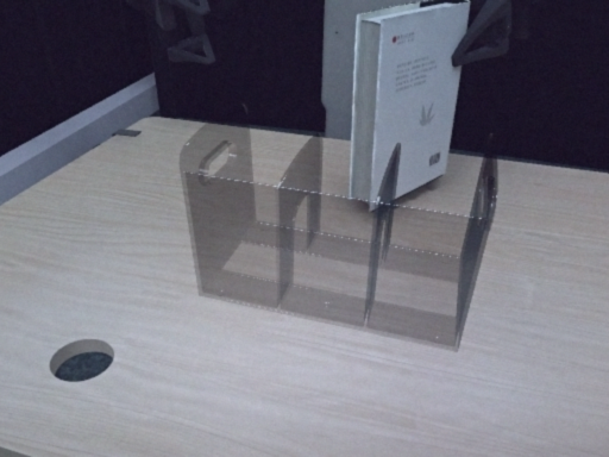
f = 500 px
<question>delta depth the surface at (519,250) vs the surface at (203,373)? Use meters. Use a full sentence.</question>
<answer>From the camera, the surface at (519,250) is more distant than the surface at (203,373) by 0.15m.</answer>
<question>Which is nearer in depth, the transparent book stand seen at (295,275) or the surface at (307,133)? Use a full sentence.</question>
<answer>For the transparent book stand seen at (295,275) versus the surface at (307,133), closer to the camera is the transparent book stand seen at (295,275).</answer>
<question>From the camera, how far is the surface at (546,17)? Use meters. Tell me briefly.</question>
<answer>The surface at (546,17) is at a depth of 2.01m.</answer>
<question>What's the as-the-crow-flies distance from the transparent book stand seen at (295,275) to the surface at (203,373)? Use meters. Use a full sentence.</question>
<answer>The vector from the transparent book stand seen at (295,275) to the surface at (203,373) has a length of 0.11m.</answer>
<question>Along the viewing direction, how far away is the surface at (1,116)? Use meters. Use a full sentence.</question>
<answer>The z-distance from the camera to the surface at (1,116) is 1.91m.</answer>
